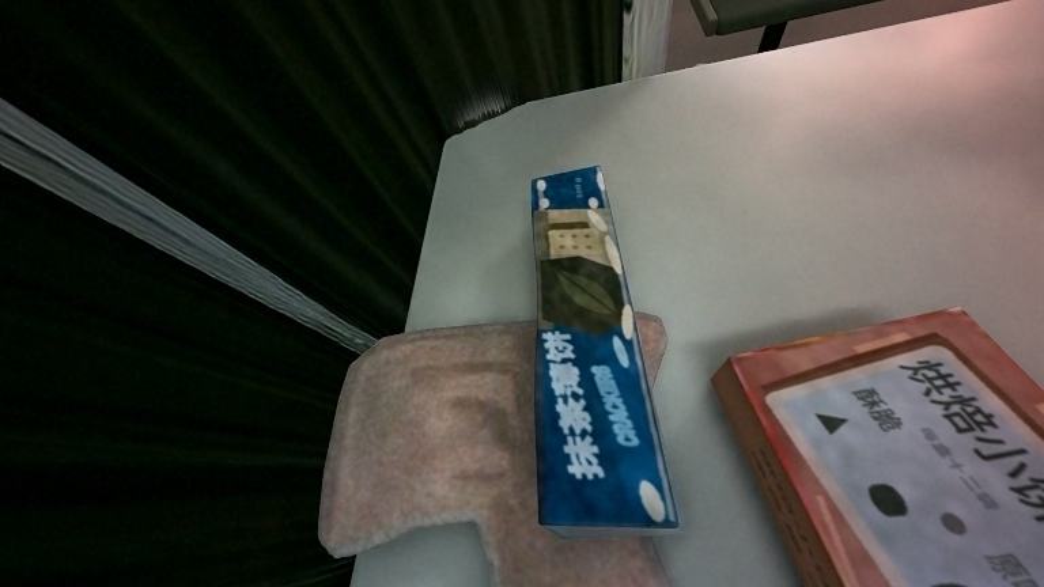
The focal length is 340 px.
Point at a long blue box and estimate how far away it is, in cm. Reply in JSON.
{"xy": [606, 386], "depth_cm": 15.8}
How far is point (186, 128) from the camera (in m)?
0.273
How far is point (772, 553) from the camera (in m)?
0.147
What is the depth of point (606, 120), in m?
0.312
